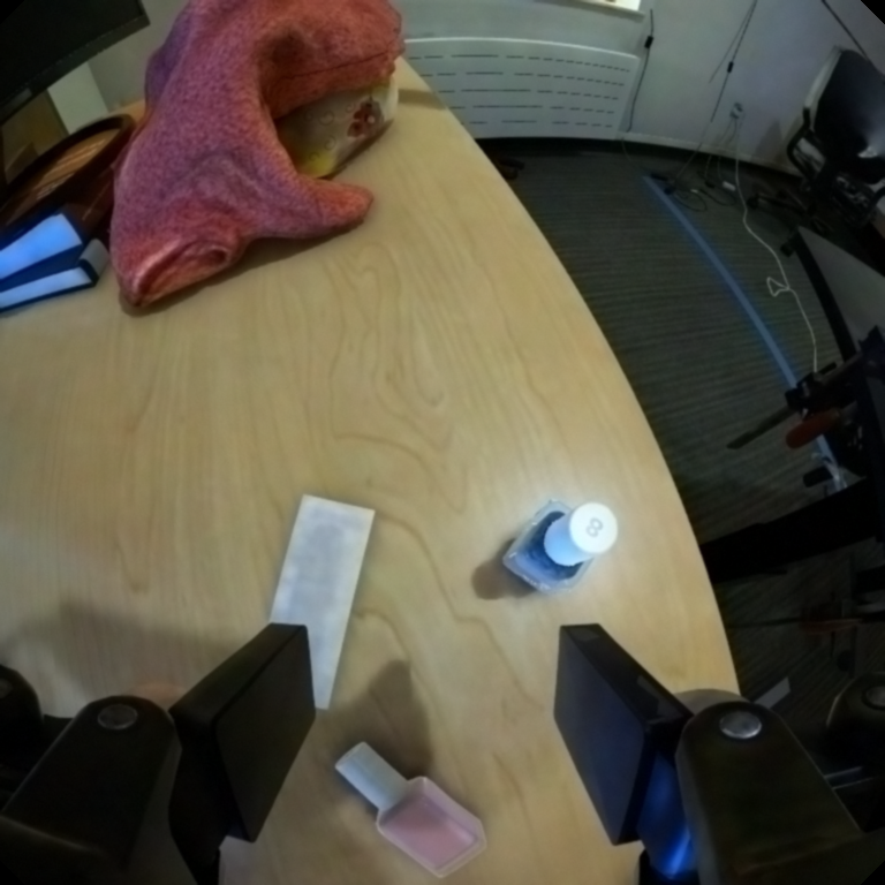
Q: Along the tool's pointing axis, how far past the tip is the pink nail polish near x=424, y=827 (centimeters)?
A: Around 4.8 cm to go.
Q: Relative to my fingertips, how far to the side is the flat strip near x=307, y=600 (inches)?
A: Probably 2.3 in to the left.
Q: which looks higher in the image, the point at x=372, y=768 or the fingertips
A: In the image, the fingertips appear higher than the point at x=372, y=768.
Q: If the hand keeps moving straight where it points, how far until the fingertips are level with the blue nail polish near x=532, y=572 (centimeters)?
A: Estimated 8.5 cm.
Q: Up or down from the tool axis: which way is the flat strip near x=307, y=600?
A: It's down in the gripper's frame.
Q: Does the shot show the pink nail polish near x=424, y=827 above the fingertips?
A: No.
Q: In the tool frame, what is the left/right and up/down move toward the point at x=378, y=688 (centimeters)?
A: The alignment correction needed for the point at x=378, y=688 in gripper coordinates is 2.6 cm to the left and 5.8 cm down.
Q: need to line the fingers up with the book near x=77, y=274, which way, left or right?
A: The book near x=77, y=274? left.
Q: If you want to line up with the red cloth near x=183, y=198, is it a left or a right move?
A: From what I can see, left.
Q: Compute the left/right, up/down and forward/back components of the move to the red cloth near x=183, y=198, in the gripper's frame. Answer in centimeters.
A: The gripper should go 14.8 cm to the left, 19.2 cm up and 9.7 cm forward.
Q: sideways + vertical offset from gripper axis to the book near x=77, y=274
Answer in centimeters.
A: The sideways and vertical offset from the gripper's axis to the book near x=77, y=274 is 30.0 cm to the left and 19.2 cm up.
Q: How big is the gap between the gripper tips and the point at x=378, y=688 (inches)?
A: Looks like 4.4 in.
